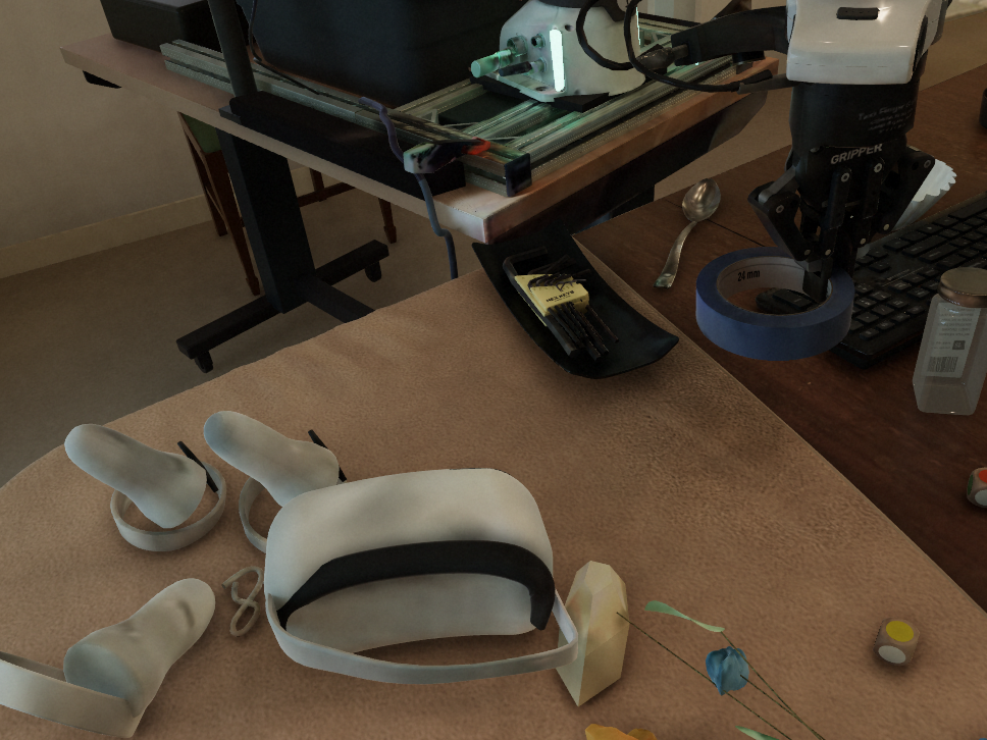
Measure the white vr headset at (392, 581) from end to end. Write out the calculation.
Physical size: about 16.9 cm
Edge pixels: (265, 597), (552, 563)
Size in pixels = sqrt((552 - 265)^2 + (597 - 563)^2) = 289 px
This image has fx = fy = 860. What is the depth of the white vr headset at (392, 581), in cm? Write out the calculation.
Distance = focal length * physical size / size in pixels = 860 * 16.9 / 289 = 50.3 cm
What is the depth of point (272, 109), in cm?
117.5
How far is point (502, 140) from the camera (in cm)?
102.0
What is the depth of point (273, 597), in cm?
50.0
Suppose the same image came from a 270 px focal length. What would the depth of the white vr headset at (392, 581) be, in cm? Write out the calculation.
Distance = focal length * physical size / size in pixels = 270 * 16.9 / 289 = 15.8 cm
